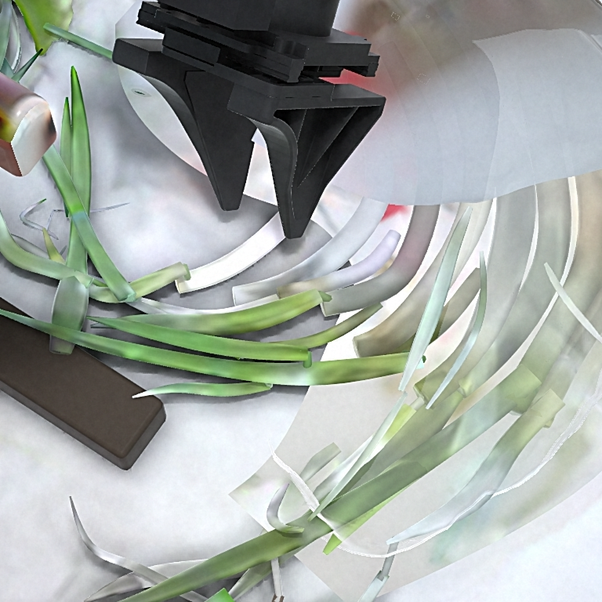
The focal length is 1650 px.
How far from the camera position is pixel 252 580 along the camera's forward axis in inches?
29.02

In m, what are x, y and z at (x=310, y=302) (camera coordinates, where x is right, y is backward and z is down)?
(0.005, -0.779, 0.001)

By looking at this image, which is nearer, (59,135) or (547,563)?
(547,563)

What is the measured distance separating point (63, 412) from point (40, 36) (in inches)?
8.45

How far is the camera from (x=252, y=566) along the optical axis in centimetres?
70.7

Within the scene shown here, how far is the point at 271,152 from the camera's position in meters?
0.73

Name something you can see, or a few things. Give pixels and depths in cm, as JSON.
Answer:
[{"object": "long green onion", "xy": [188, 279], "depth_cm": 79.2}, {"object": "folding stool", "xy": [108, 430], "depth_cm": 75.1}]

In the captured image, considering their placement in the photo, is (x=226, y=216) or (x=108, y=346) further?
(x=226, y=216)

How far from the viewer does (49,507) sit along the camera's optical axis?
2.504 feet

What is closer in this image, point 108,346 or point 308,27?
point 308,27

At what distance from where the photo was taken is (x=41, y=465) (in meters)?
0.77

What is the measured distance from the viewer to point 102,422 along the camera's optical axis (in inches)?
29.62

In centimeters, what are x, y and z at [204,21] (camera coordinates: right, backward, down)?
(-4.1, -69.4, -11.8)

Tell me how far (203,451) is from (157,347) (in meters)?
0.06

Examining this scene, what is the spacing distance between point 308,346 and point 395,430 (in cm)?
6.0

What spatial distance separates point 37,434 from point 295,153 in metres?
0.18

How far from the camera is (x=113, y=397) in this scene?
75.7 cm

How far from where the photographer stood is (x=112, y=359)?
31.14 inches
